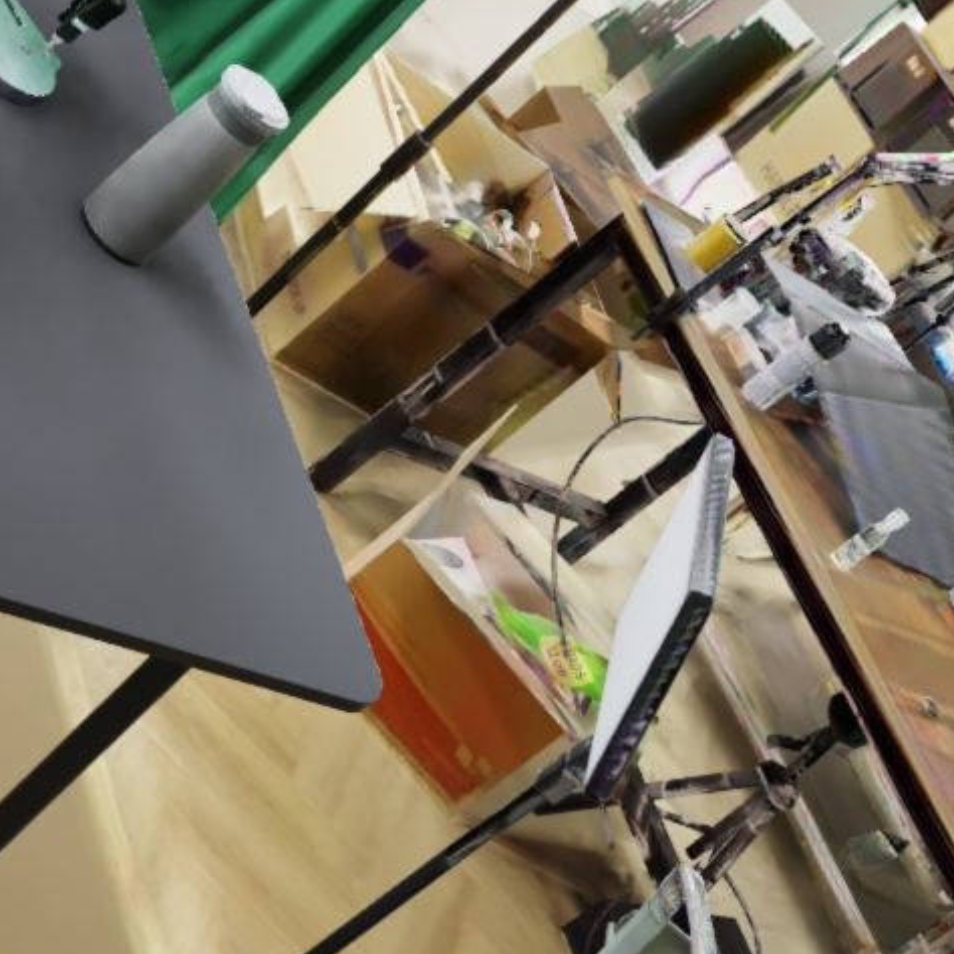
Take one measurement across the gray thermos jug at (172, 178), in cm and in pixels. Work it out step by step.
Physical size ≈ 9.1 cm
Endpoints: (142, 146), (201, 209)
Size in the image = √((201 − 142)² + (209 − 146)²) = 86 px
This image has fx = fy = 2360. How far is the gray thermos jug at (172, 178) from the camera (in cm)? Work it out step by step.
Depth = focal length × physical size / size in the image = 2360 × 9.1 / 86 = 249.7 cm
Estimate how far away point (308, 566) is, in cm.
242.8
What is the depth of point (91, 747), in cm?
244.6
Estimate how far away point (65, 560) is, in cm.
210.7
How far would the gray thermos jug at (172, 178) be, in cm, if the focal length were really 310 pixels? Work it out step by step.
Depth = focal length × physical size / size in the image = 310 × 9.1 / 86 = 32.8 cm
